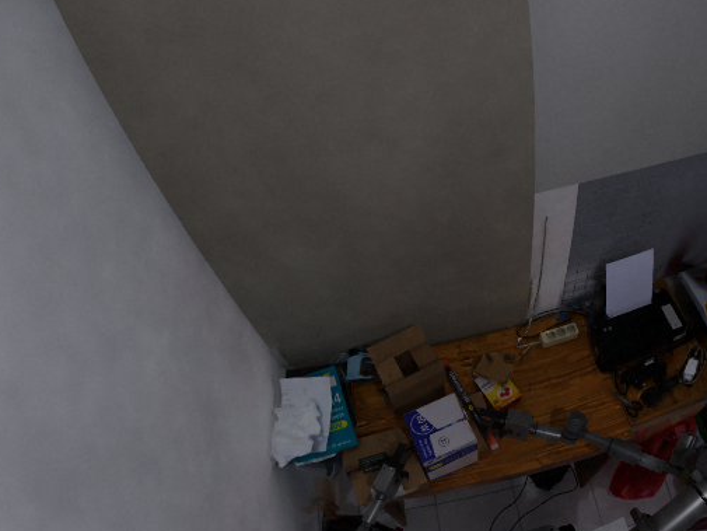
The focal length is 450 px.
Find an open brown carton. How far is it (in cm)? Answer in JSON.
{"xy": [416, 374], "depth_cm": 136.2}
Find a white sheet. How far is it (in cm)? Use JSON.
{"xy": [289, 387], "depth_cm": 165.2}
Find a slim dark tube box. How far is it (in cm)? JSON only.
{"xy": [465, 398], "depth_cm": 142.7}
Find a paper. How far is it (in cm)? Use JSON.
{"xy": [627, 282], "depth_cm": 142.7}
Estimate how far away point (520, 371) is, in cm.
154.7
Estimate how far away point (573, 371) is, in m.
1.47
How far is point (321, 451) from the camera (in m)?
1.42
